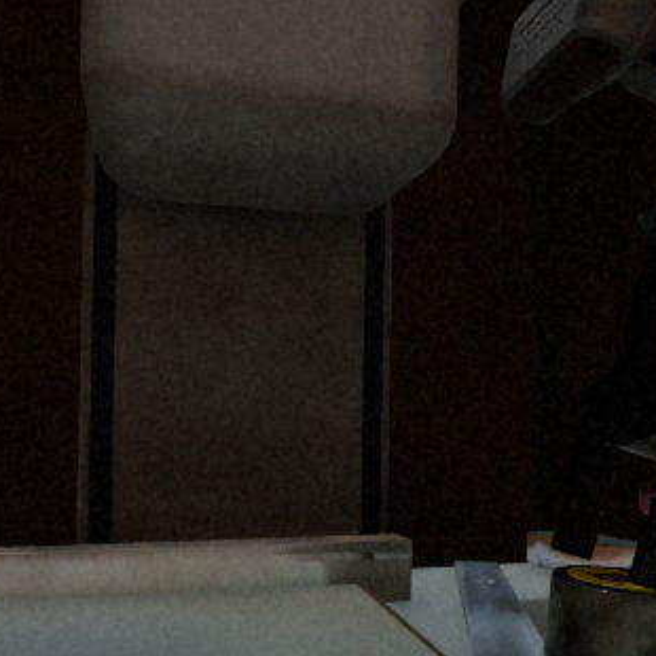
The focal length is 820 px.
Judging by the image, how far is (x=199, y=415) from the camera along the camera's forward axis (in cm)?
59.9

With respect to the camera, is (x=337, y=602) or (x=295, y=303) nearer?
(x=337, y=602)

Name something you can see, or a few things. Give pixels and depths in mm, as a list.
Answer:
- single loose metal bar (492,597): 423 mm

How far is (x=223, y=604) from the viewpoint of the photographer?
391 millimetres

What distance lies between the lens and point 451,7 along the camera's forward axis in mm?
478

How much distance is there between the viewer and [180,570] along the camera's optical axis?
16.36 inches

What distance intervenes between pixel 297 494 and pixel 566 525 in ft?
0.940

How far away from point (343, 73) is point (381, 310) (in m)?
0.223

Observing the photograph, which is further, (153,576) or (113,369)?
(113,369)

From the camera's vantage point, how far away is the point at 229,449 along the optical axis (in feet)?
1.973

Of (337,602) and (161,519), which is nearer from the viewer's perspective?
(337,602)

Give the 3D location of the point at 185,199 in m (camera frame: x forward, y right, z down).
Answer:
(0.571, -0.094, -0.085)

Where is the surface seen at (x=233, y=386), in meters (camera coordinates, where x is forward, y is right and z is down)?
(0.606, -0.068, 0.043)

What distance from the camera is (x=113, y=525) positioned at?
0.580 metres

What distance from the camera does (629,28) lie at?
0.282 m

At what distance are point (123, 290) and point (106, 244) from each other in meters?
0.034

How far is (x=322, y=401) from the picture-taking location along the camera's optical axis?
619 mm

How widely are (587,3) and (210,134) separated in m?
0.223
